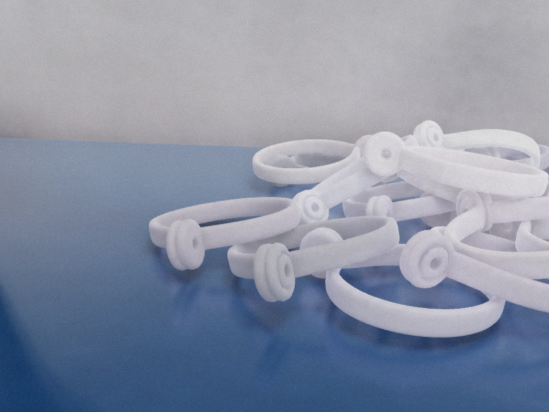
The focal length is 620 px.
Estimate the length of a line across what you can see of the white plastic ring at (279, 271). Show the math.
Actual span ≈ 3.9 cm
Edge pixels: (243, 278), (398, 230)
Span in the image = √((398 - 243)² + (278 - 230)²) = 162 px
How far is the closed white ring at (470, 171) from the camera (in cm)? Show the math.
Actual span ≈ 5.3 cm
Edge pixels: (364, 148), (544, 191)
Span in the image = √((544 - 364)² + (191 - 148)²) = 185 px
Distance from the camera = focal length · actual span / span in the image = 620 · 5.3 / 185 = 17.8 cm
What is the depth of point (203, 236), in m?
0.163
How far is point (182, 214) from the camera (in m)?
0.196
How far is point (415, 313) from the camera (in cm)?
12.7
